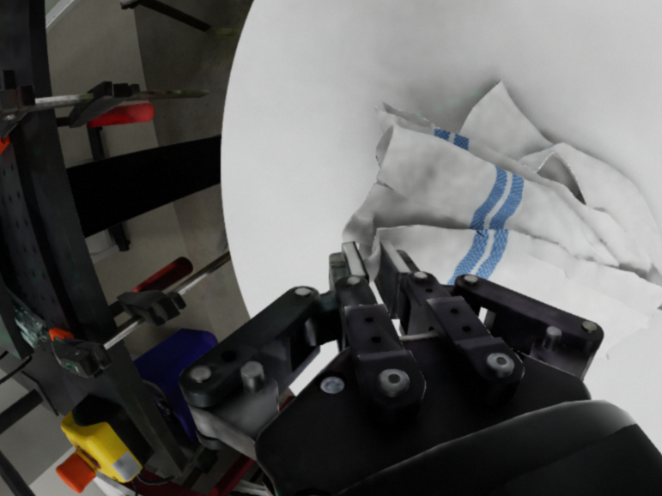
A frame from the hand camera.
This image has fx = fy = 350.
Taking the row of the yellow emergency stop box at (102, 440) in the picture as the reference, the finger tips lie above it.
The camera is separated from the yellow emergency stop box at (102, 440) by 26.4 centimeters.
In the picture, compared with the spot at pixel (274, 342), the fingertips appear higher.
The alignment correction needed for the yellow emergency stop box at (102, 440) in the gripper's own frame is 23.2 centimeters to the left and 22.2 centimeters down.
